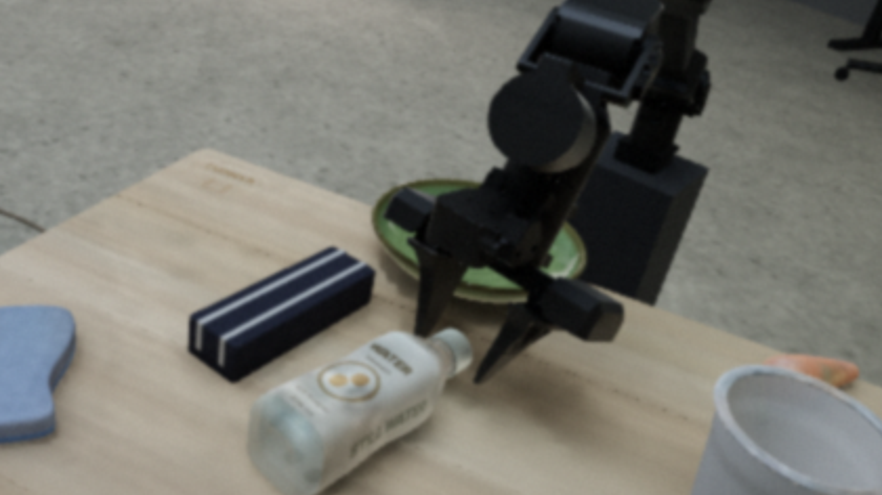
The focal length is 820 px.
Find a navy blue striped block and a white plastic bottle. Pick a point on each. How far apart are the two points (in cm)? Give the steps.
Navy blue striped block: pixel (246, 336), depth ≈ 57.7 cm
White plastic bottle: pixel (351, 393), depth ≈ 51.0 cm
Gap across the image ≈ 8.3 cm
Depth gap = 57.7 − 51.0 = 6.7 cm
Distance = √(gap across the image² + depth gap²) = √(8.3² + 6.7²) = 10.7 cm
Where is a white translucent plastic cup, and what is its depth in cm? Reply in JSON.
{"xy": [826, 462], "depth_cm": 49.2}
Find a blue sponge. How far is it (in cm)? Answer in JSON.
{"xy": [3, 405], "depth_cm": 50.4}
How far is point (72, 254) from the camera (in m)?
0.683
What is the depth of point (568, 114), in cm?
48.0
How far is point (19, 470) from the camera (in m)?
0.487
